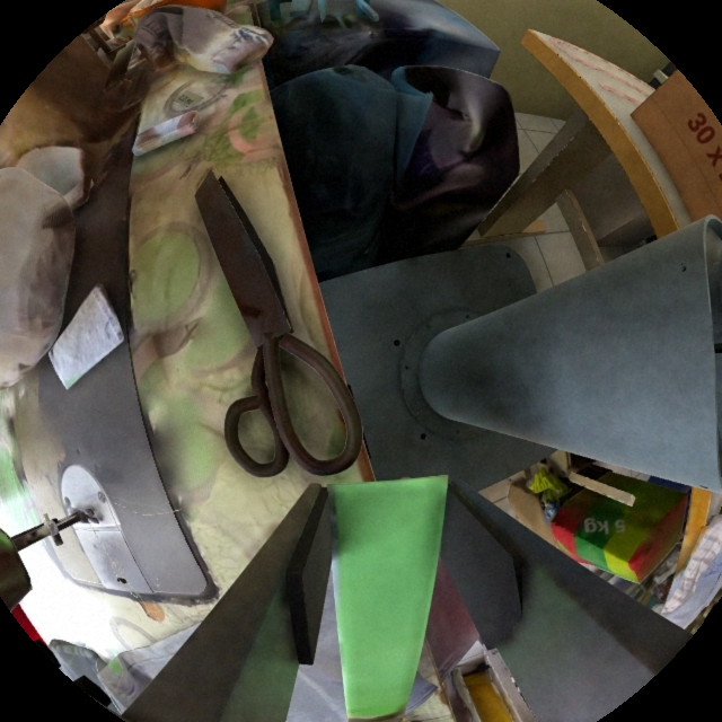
- the green strip at 378,680 vs the small pale gray block at 72,359 nearer: The green strip.
- the dark clothes at 443,128 vs the dark brown scissors at 240,260 nearer: The dark brown scissors.
- the crumpled gray cloth at 252,45 vs the spot at 458,502 nearer: The spot at 458,502.
- the spot at 282,35 vs the spot at 445,600 nearer: The spot at 445,600.
- the spot at 429,416 vs the spot at 149,448 nearer: The spot at 149,448.
